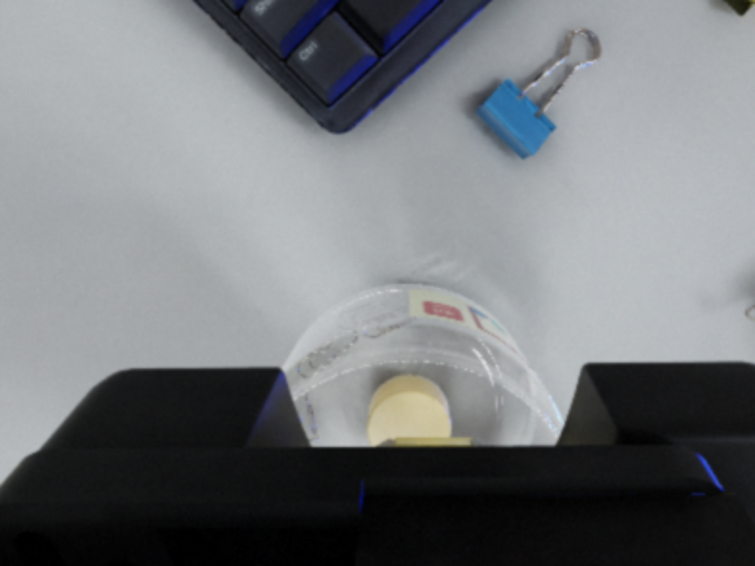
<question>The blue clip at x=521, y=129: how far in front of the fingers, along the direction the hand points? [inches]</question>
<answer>2.6 in</answer>
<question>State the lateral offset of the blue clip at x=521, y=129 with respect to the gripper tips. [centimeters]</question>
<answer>Right: 3.2 cm</answer>
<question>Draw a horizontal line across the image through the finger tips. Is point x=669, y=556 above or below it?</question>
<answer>Below</answer>
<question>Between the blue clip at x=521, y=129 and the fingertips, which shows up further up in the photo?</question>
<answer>The blue clip at x=521, y=129</answer>
